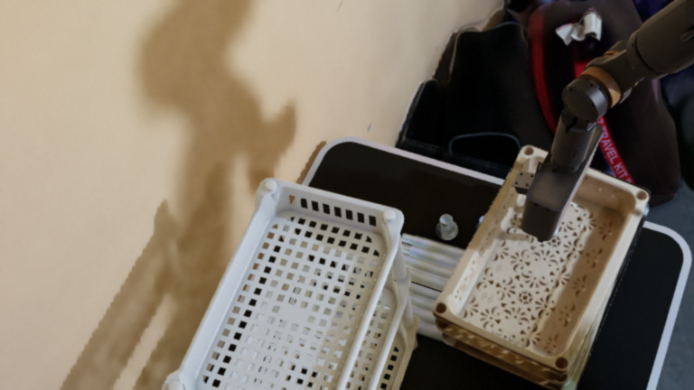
Say how far the crumpled white paper near [579, 32] is from the white tube near [456, 252]. (in centimeters)
81.0 centimeters
Find the depth of the surface at [572, 143]. (in centimeters)
106.0 centimeters
what's the real distance the surface at [15, 342] to the white foot cap near [443, 231]
(in centimeters)
66.7 centimeters
How far off is the surface at [15, 342] from whoever took this picture in centimeters?
92.2 centimeters
camera to the crumpled white paper near [579, 32] distance pls
(in centimeters)
194.0 centimeters
How far away from the viewer does the white tube near [456, 252] sit in centimeters?
134.4 centimeters
More than 43 centimeters between the camera and the white basket tray near [268, 207]? Answer yes or no.
yes
Distance of the white foot cap near [443, 231] from the lens in centimeters?
137.2 centimeters
